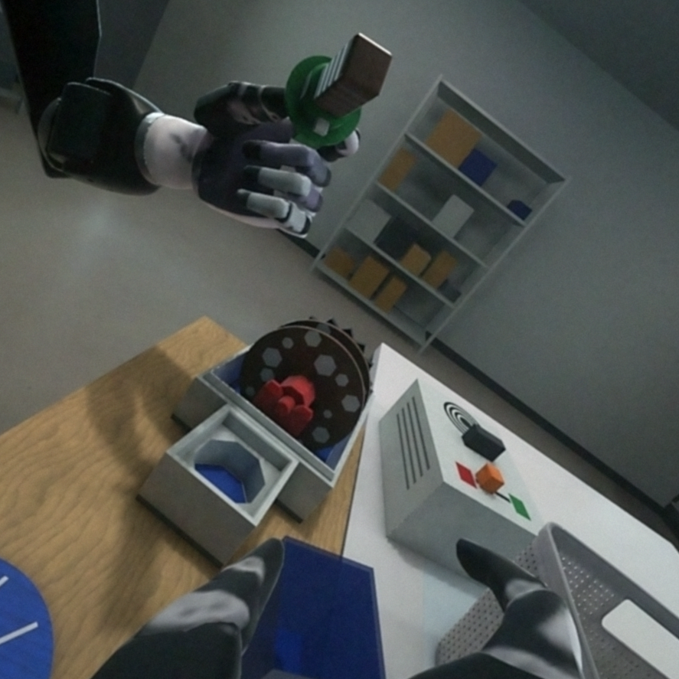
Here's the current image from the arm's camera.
### Using depth, how far is pixel 341,418 from the grey box near 227,465 in centimetres? Format: JSON
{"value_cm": 9.6}

### Does the brown striped block near 341,79 sit beyond the 30 centimeters mark from the camera? Format: JSON
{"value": false}

### Distance of the brown striped block near 341,79 relative to the green knob near 301,77 in centimetres? Format: JSON
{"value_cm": 5.9}

### Find which of the green knob near 301,77 and pixel 341,418 lies farther from the camera. Format: JSON
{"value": "pixel 341,418"}

### What's the z-distance of pixel 18,282 from the camera in centimetres? Format: JSON
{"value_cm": 140.7}

